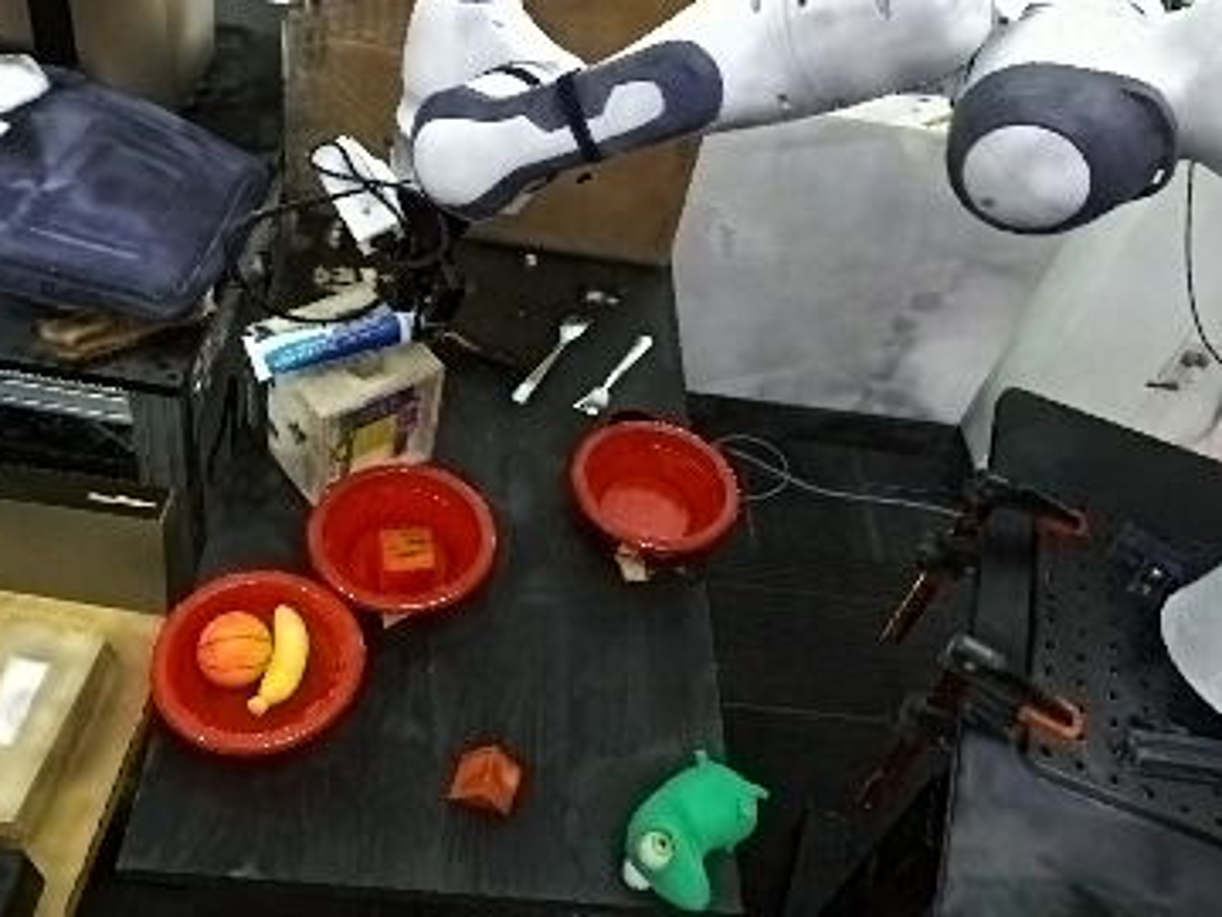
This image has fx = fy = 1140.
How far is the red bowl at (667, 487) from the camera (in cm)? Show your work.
Real size ≈ 17.5 cm
Opposite edges: (571, 487), (735, 487)
Size in the image = 735 - 571 = 164 px
Depth = focal length × real size / size in the image = 1140 × 17.5 / 164 = 121.6 cm
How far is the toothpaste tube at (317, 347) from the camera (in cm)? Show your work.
Real size ≈ 15.2 cm
Opposite edges: (251, 358), (410, 332)
Size in the image = √((410 - 251)² + (358 - 332)²) = 161 px
Depth = focal length × real size / size in the image = 1140 × 15.2 / 161 = 107.6 cm
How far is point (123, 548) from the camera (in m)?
1.21
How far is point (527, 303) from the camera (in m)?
1.43
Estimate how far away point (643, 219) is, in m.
1.47
